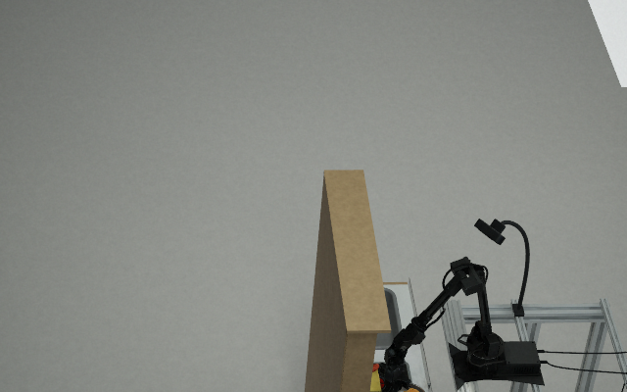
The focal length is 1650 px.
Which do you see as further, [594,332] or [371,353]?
[594,332]

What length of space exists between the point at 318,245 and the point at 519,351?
2.075ft

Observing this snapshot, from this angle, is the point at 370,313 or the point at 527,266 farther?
the point at 527,266

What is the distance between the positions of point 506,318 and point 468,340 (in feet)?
0.987

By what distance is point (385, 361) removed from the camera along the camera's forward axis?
4.332 meters

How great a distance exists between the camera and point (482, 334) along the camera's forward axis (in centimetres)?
438.3

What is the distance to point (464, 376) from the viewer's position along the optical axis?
4.429 metres

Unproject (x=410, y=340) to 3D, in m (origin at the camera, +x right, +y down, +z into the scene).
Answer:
(0.252, 0.373, 4.256)

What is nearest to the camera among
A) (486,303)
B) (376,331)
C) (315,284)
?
(376,331)

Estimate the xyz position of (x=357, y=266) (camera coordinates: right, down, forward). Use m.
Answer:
(0.111, 0.179, 4.202)

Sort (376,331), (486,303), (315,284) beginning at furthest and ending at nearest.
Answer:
(315,284) > (486,303) > (376,331)

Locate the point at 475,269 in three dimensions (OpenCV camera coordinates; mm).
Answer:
(415, 187, 4221)

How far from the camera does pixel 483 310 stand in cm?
431.4

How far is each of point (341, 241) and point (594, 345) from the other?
3.134 ft

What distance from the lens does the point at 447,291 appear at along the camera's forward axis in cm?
422.2

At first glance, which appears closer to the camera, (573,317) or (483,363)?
(483,363)

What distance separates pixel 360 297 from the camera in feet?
13.493

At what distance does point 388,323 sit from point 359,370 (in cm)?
16.3

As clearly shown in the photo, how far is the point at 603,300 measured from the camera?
4.716 metres

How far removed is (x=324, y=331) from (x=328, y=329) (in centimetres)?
9.3

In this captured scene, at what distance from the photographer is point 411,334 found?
13.977 ft

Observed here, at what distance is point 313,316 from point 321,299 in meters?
0.238

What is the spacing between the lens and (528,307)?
4.695m
